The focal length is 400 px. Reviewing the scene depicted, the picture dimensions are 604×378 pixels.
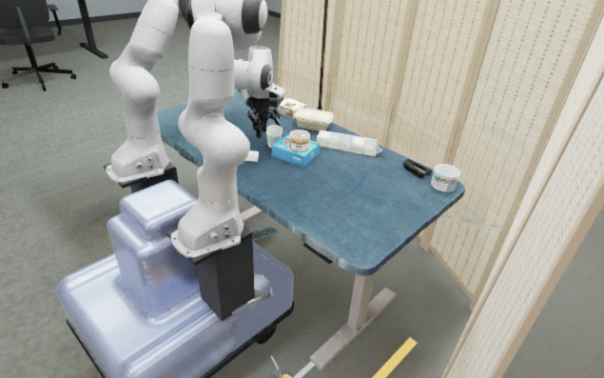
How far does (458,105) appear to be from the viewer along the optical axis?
191.0 centimetres

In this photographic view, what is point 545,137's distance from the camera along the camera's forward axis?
1.460 meters

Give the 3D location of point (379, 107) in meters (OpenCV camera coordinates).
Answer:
(0.468, -0.495, 2.417)

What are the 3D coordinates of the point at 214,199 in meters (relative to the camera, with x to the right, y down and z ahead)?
(-0.250, 0.029, 1.182)

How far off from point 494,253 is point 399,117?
0.932 meters

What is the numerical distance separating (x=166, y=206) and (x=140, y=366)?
502mm

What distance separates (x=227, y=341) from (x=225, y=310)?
0.178 metres

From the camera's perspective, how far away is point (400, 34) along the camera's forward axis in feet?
7.003

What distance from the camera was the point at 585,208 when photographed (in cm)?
61.1

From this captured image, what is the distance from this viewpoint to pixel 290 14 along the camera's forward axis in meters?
2.634

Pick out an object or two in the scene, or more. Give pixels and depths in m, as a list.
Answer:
- blue cracker box (292, 156): 1.657 m

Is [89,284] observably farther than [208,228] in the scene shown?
Yes

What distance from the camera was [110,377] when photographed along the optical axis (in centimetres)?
134.7

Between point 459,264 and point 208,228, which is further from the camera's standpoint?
point 459,264

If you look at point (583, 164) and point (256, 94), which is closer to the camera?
point (583, 164)

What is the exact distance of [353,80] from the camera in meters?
2.480

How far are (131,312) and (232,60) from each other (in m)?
0.989

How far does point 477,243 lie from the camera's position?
75.66 inches
